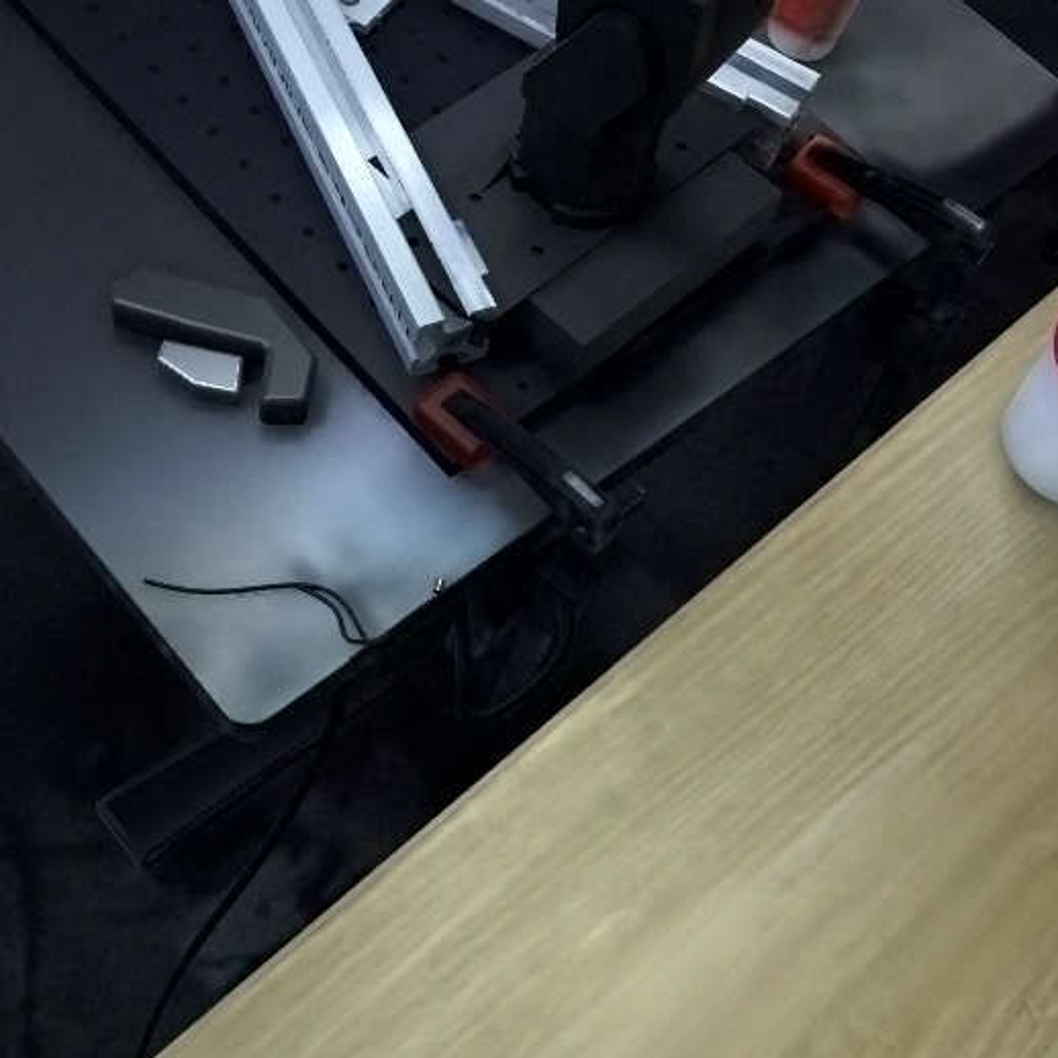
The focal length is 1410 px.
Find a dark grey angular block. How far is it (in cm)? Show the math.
Location: (229, 331)
Opposite edges: (110, 301), (316, 379)
Size in pixels = √((316 - 110)² + (379 - 301)²) = 220 px
Real size ≈ 10.0 cm
Depth = focal length × real size / size in pixels = 1410 × 10.0 / 220 = 64.1 cm
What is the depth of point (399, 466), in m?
0.633
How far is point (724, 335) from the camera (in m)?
0.687
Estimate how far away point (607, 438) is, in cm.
65.2
